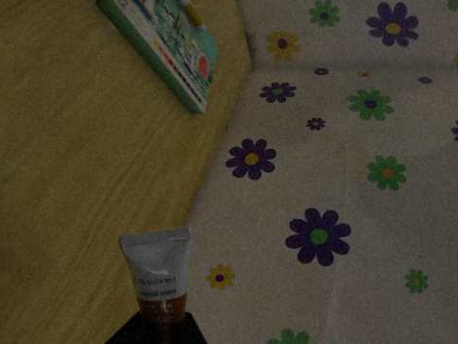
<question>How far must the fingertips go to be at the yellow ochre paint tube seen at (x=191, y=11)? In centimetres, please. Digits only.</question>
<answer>28.4</answer>
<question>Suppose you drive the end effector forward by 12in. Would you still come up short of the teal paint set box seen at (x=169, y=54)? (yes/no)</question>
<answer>no</answer>
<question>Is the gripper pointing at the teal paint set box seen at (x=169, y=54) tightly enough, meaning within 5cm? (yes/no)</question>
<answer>no</answer>
